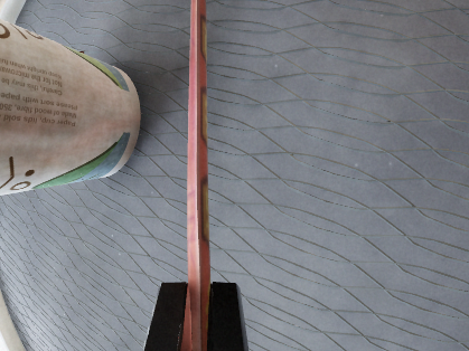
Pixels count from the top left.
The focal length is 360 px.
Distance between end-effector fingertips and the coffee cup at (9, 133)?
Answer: 8.1 centimeters in a straight line.
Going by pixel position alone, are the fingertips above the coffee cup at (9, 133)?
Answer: No.
